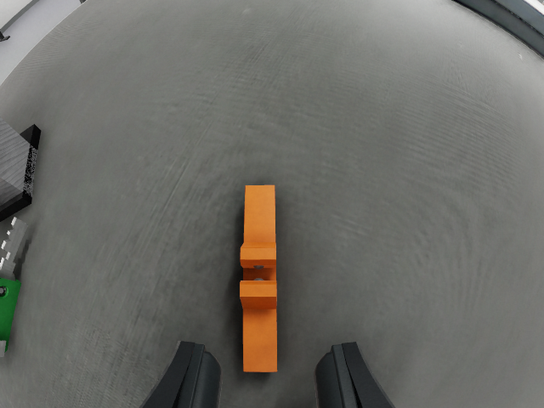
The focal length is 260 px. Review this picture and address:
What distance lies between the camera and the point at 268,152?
16.9cm

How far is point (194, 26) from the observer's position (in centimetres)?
23.2

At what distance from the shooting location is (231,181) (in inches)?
6.33

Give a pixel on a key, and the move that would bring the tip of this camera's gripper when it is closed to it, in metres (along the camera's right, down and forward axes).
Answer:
(9, 266), offset (-0.193, -0.018, 0.026)

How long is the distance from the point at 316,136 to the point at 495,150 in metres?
0.171

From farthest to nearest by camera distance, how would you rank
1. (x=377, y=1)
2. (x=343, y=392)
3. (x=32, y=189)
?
(x=377, y=1) > (x=32, y=189) > (x=343, y=392)

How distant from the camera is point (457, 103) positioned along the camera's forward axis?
19.2cm

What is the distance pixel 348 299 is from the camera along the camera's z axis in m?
0.134

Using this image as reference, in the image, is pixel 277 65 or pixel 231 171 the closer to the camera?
pixel 231 171

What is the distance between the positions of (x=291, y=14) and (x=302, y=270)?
10.48 inches

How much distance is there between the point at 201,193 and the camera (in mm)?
158

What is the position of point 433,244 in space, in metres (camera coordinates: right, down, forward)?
(0.103, 0.026, 0.145)

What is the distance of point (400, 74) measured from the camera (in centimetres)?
20.2

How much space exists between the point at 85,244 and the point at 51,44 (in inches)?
14.78

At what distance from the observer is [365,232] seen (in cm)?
14.8

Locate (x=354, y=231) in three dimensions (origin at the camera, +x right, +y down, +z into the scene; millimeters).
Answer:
(48, 16, 149)

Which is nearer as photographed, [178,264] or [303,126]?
[178,264]

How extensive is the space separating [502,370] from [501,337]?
2.7cm
